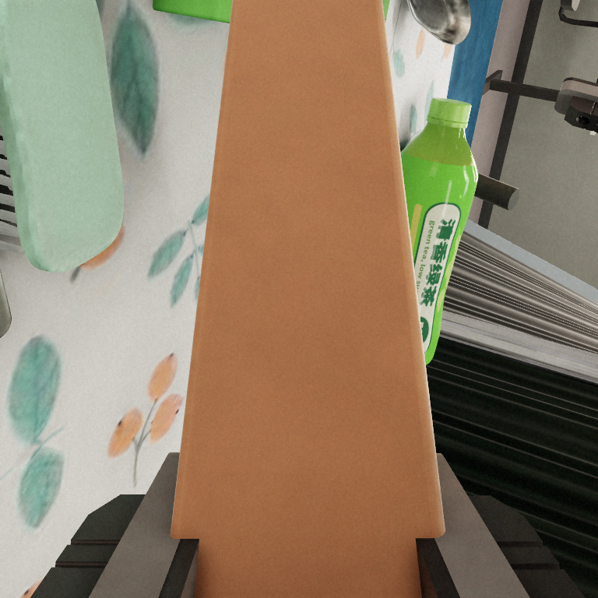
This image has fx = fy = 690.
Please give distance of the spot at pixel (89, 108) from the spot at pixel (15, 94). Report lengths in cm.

approximately 2.4 cm

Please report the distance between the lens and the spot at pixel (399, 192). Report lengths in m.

approximately 0.083 m

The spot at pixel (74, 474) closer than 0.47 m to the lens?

yep

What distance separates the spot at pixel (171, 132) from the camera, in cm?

approximately 25.5 cm

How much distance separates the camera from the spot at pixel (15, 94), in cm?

approximately 16.0 cm

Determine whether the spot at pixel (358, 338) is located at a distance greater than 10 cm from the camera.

nope

